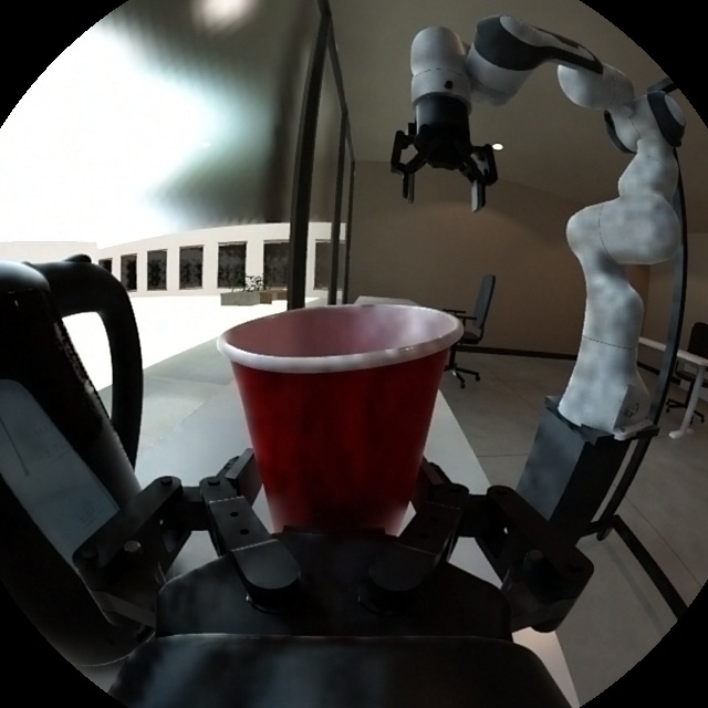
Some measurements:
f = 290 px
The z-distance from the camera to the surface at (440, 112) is 27.1 centimeters.
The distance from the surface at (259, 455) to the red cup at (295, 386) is 3.7 centimeters.
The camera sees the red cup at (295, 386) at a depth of 7.2 centimeters.
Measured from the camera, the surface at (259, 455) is 9.1 centimeters away.
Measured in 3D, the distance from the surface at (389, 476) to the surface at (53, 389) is 13.5 centimeters.
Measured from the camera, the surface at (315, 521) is 8.6 centimeters away.
